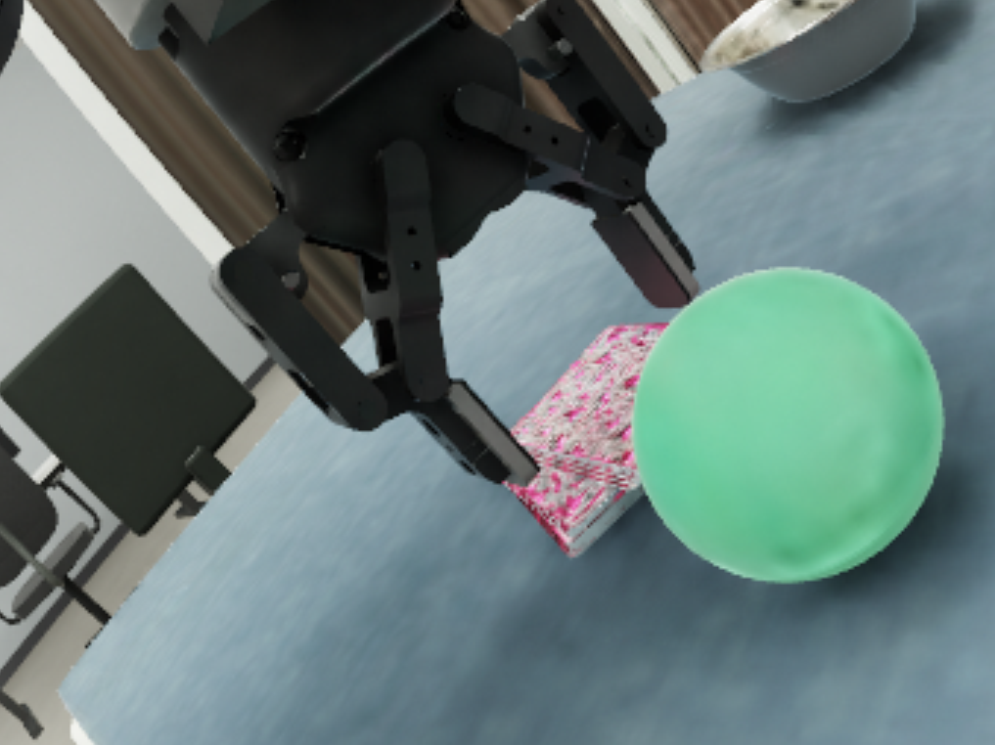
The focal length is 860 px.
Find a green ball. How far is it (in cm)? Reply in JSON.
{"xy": [732, 441], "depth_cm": 14.3}
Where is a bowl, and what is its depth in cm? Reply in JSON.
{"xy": [826, 21], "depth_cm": 36.0}
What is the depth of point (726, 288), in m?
0.162
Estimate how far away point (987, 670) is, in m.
0.128
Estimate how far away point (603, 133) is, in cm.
28.0
